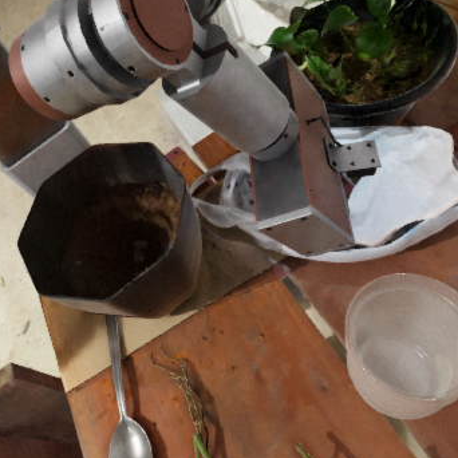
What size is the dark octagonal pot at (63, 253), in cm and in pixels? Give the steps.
Physical span ≈ 18.8 cm
Opposite edges: (21, 230), (200, 230)
Span in pixels = 200 − 21 = 179 px
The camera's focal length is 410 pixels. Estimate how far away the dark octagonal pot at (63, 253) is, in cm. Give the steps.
Distance from the camera = focal length × physical span ÷ span in pixels = 410 × 18.8 ÷ 179 = 43.1 cm
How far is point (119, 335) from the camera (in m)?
0.488
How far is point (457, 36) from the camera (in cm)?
43.2
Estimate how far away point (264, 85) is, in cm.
26.3
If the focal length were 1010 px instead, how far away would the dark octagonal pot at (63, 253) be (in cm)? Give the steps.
Distance from the camera = focal length × physical span ÷ span in pixels = 1010 × 18.8 ÷ 179 = 106.1 cm
